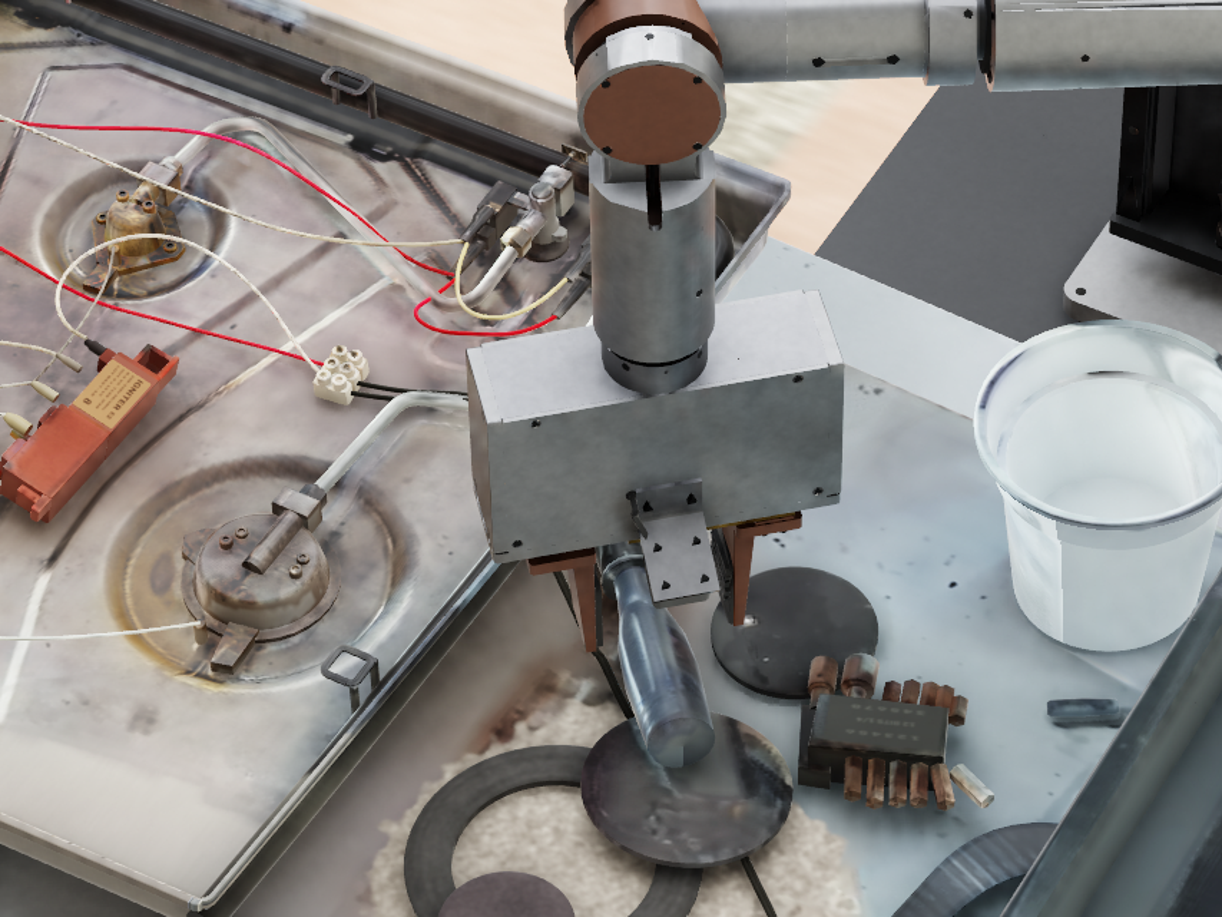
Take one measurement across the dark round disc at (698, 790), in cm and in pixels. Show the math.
Actual span ≈ 9.0 cm
Edges: (581, 797), (791, 785)
Apparent span = √((791 - 581)² + (797 - 785)²) = 210 px
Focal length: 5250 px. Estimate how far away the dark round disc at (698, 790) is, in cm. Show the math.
Distance = focal length × actual span / apparent span = 5250 × 9.0 / 210 = 225.0 cm
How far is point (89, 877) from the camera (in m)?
2.175
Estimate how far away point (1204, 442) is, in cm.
226.9
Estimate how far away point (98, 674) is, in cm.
225.2
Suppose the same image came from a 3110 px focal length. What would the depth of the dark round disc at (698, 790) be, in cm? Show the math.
Distance = focal length × actual span / apparent span = 3110 × 9.0 / 210 = 133.3 cm
